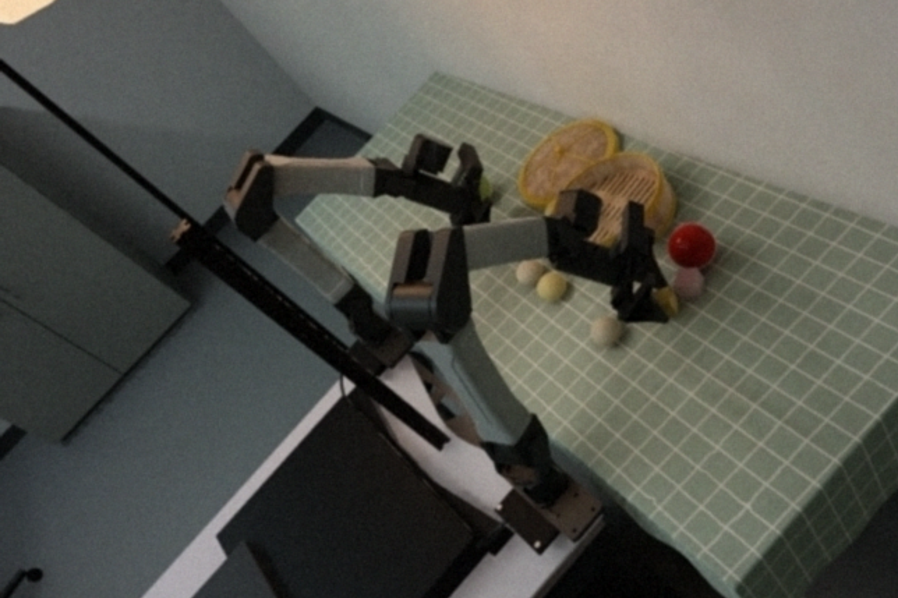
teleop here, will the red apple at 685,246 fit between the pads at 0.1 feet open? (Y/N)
N
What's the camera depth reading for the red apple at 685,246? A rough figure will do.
The camera is 4 feet from the red apple at 685,246.
